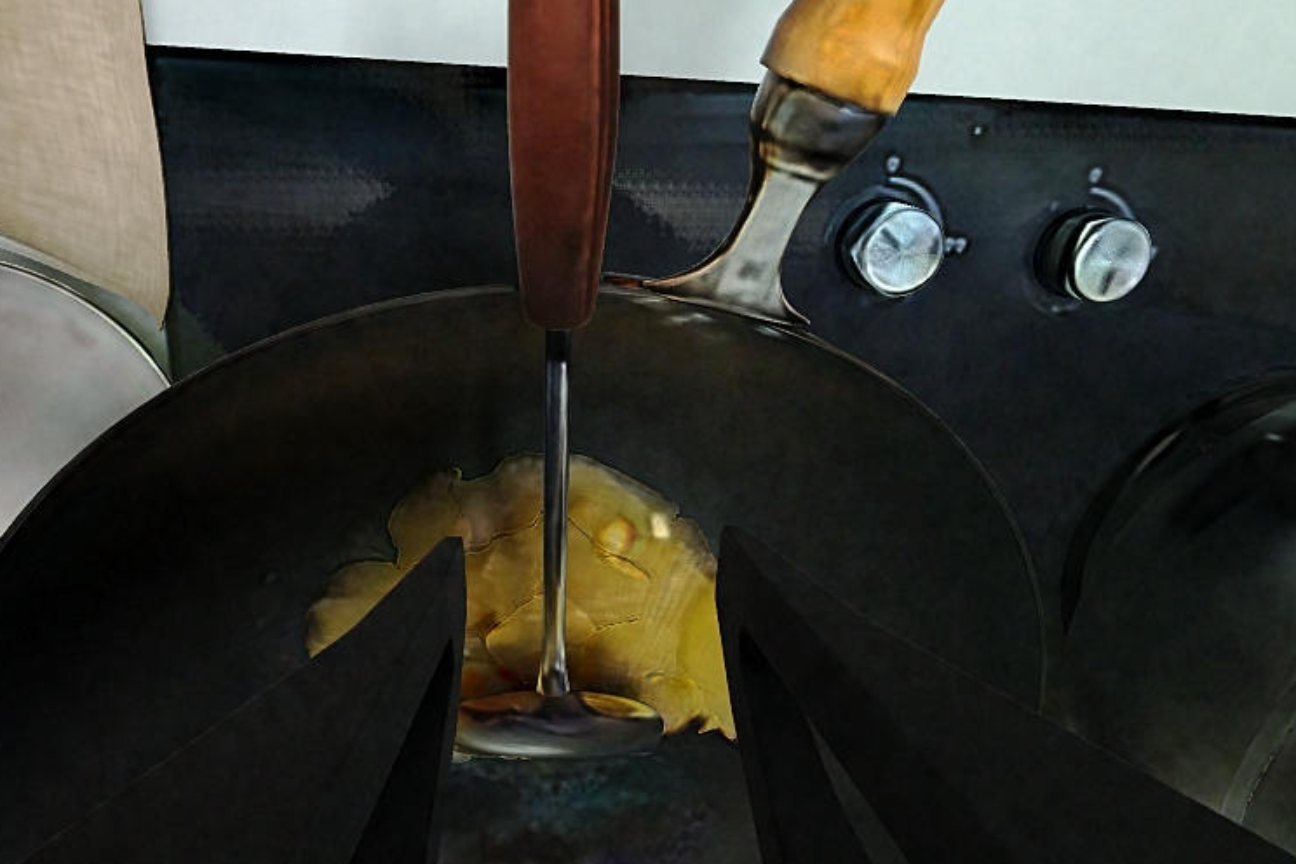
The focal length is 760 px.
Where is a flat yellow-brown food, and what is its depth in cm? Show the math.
Pixel: (594, 495)
Edges: (592, 541), (628, 475)
Size in pixels = sqrt((628 - 592)**2 + (541 - 475)**2) = 75 px
Actual size ~ 3.0 cm
Distance from the camera = focal length * actual size / size in pixels = 760 * 3.0 / 75 = 30.4 cm
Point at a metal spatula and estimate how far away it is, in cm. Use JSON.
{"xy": [577, 11], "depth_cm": 13.2}
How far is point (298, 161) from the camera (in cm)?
32.0
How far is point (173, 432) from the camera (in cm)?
21.2
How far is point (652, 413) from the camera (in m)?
0.28
